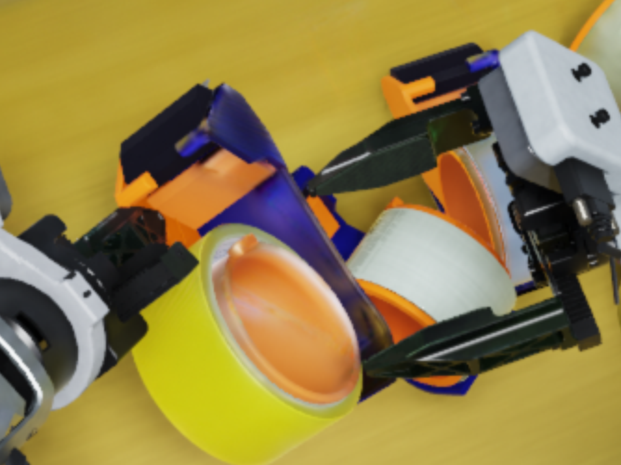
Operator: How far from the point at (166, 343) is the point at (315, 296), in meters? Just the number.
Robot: 0.080
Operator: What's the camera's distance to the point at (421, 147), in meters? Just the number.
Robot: 0.662
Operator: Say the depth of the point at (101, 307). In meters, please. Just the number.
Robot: 0.620
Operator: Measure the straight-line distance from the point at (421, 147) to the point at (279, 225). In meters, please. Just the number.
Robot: 0.088
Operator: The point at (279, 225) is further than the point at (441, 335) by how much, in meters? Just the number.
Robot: 0.106
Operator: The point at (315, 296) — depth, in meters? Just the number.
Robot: 0.707
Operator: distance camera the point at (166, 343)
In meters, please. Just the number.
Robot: 0.655
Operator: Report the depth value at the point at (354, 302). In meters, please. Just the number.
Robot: 0.714
